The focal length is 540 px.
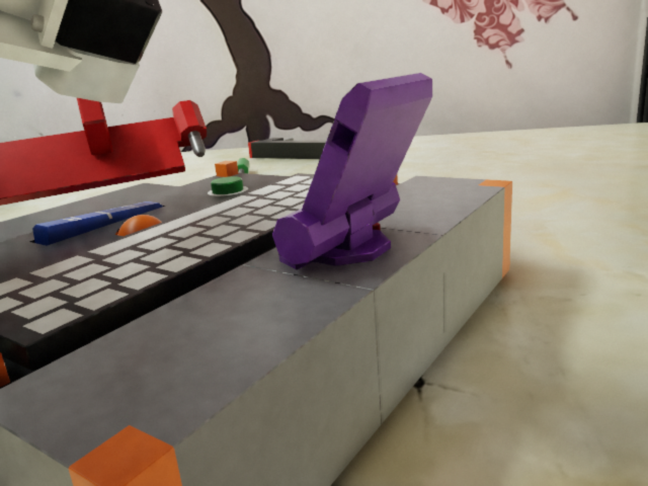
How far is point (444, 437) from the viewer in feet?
0.50

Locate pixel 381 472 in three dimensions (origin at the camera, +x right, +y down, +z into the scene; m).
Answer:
(0.015, 0.061, 0.141)

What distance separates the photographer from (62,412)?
0.10 m

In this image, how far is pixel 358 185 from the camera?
0.16 meters

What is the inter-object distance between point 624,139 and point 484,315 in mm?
432

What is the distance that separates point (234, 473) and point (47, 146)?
0.21 m

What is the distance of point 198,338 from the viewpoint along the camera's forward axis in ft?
0.41

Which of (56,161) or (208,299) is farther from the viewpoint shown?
(56,161)

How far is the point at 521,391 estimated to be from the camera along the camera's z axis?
0.17 meters

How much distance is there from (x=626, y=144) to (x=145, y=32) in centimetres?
49.0

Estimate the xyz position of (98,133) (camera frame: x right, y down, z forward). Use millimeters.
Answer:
(-103, -50, 244)

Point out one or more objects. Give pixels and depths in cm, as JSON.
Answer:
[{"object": "hinge", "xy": [350, 179], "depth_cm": 14.8}, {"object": "red rectangular panel", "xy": [114, 154], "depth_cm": 25.7}, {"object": "rocker switch", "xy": [60, 232], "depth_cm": 22.7}]

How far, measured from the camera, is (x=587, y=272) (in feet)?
0.82

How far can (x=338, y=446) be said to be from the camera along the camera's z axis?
13.7 centimetres

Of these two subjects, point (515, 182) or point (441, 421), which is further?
point (515, 182)

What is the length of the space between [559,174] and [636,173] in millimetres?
55

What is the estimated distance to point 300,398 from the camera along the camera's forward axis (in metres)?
0.12
